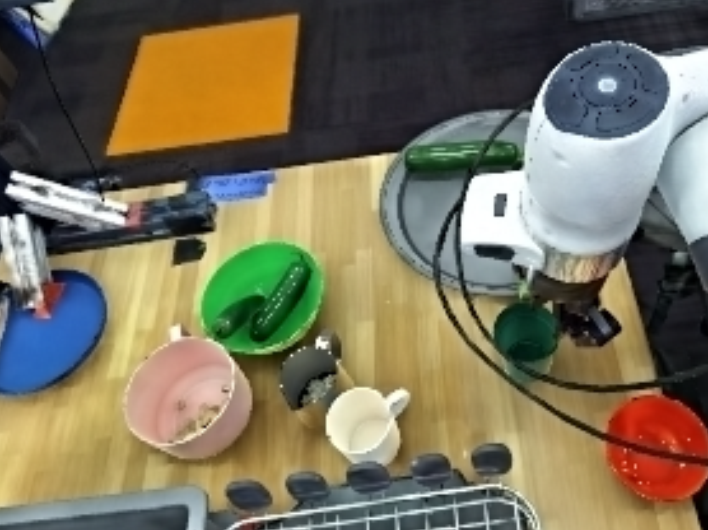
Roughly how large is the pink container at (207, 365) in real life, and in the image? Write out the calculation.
Real size ≈ 14.2 cm
Edges: (142, 360), (235, 438)
Size in the image = √((235 - 142)² + (438 - 360)²) = 121 px
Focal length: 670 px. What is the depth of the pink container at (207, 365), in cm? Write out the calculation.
Depth = focal length · real size / size in the image = 670 · 14.2 / 121 = 78.6 cm
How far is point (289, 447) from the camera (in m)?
0.797
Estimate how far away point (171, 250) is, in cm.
98.5
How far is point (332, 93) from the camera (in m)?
2.195
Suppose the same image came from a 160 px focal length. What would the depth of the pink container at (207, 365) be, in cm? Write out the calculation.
Depth = focal length · real size / size in the image = 160 · 14.2 / 121 = 18.8 cm
